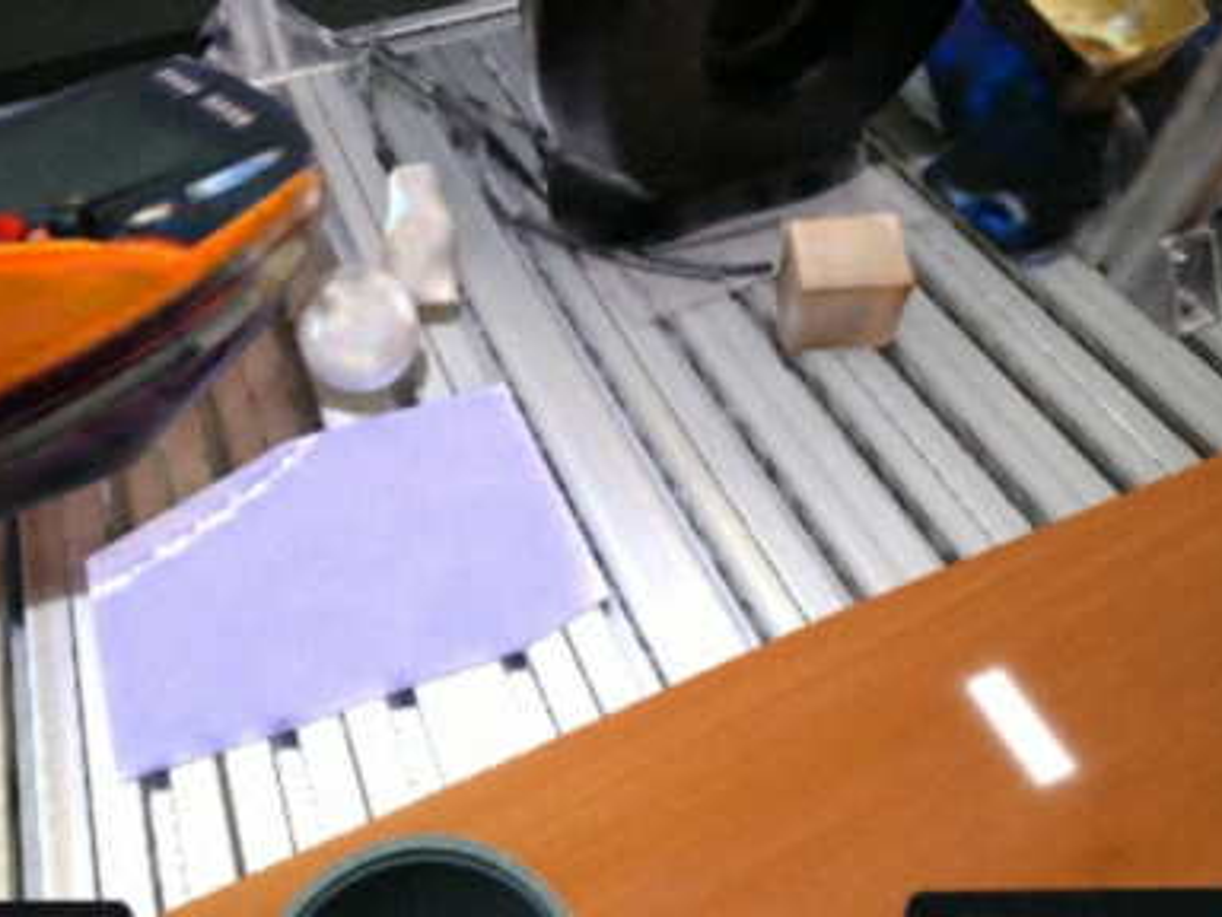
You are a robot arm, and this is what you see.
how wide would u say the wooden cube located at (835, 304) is 60 millimetres.
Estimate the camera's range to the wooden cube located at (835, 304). 400 millimetres.
